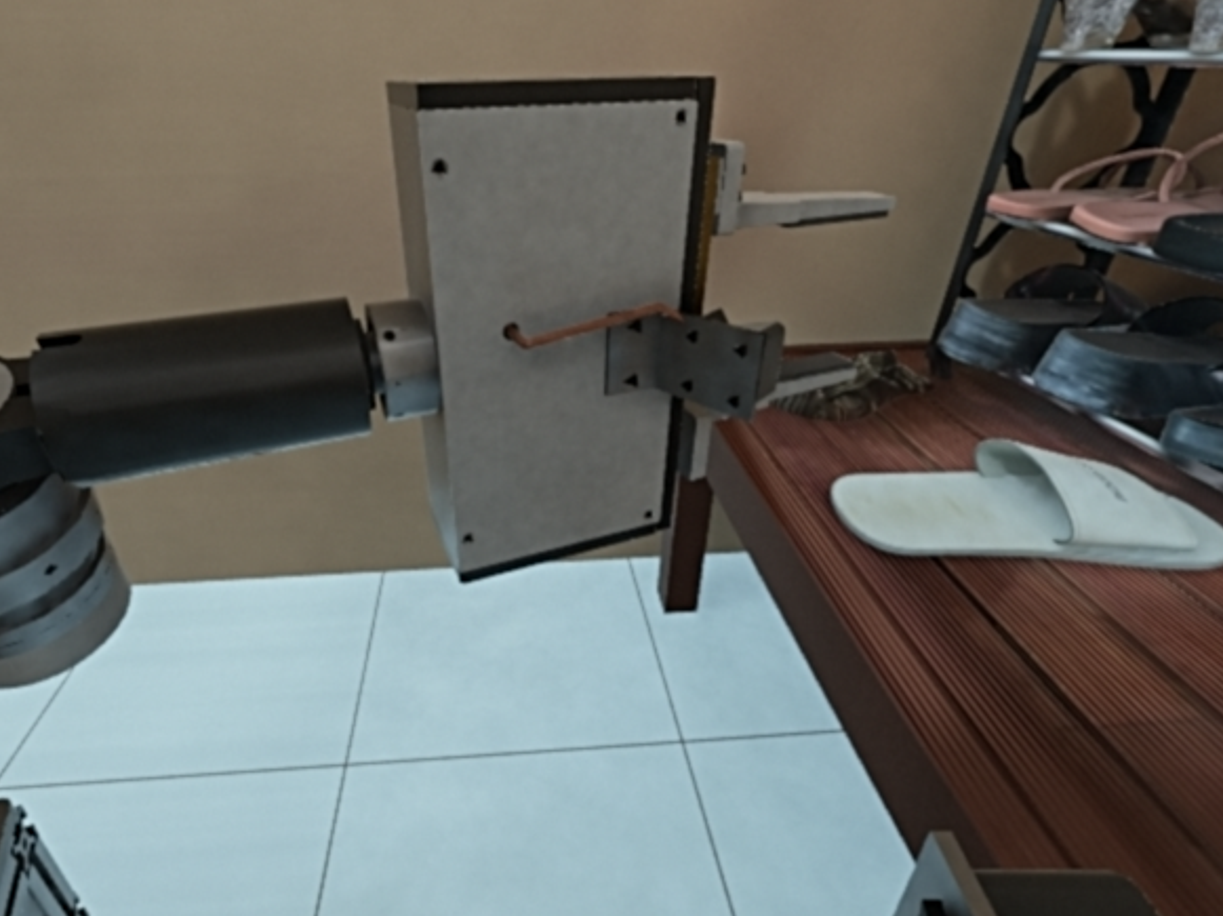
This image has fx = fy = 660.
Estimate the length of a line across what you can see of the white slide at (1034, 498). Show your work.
Real span ≈ 8.7 cm
Opposite edges: (1031, 555), (1037, 448)
Span in the image = √((1037 − 1031)² + (555 − 448)²) = 107 px
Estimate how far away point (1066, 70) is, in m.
0.635
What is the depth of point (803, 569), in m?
0.501
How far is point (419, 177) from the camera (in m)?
0.168
